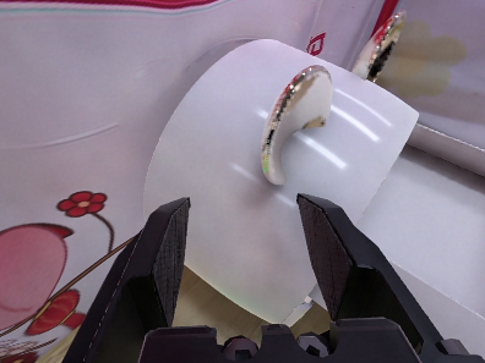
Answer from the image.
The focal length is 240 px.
how far ahead of the gripper tips is the surface at x=236, y=66 along its axis
0.10 meters
Tell me whether the jaws would still fall short of the surface at x=174, y=183 once pushed 0.11 meters along their axis.
No
In the image from the wrist camera, what shift lines the gripper up on the surface at x=298, y=226?
Right by 0.03 meters; down by 0.03 meters
Lateral offset, tool tip to the surface at x=174, y=183?
Left by 0.05 meters
To get the tool pointing straight at the surface at x=236, y=66, which way do I go and by how much?
Left by 0.00 meters; up by 0.05 meters
How far into the scene is the surface at x=298, y=226, counting from the camera?
0.14 meters
